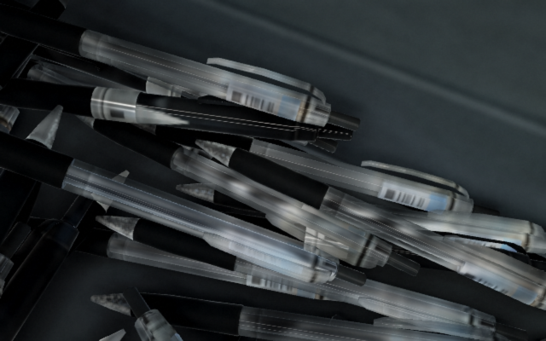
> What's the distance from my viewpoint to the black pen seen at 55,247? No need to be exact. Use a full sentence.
From where the picture was taken, the black pen seen at 55,247 is about 0.16 m away.
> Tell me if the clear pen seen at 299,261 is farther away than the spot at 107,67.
no
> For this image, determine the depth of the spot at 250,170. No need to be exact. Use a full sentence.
Along the camera's viewing axis, the spot at 250,170 is 0.18 m out.
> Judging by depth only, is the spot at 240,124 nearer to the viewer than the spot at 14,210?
no
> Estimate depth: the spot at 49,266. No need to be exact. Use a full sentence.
The depth of the spot at 49,266 is 0.16 m.
